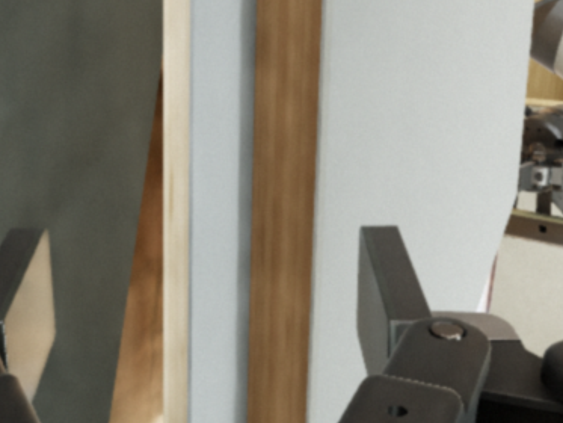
### Between the surface at (x=64, y=117) and the surface at (x=372, y=407), what's closest to the camera?
A: the surface at (x=372, y=407)
B: the surface at (x=64, y=117)
A

### Where along the depth axis is the surface at (x=150, y=12), counting from the camera?
A: 18.0cm
B: 31.4cm
B

### How do the surface at (x=101, y=305) and the surface at (x=62, y=56) compare, which is closer to the camera?
A: the surface at (x=62, y=56)
B: the surface at (x=101, y=305)
A

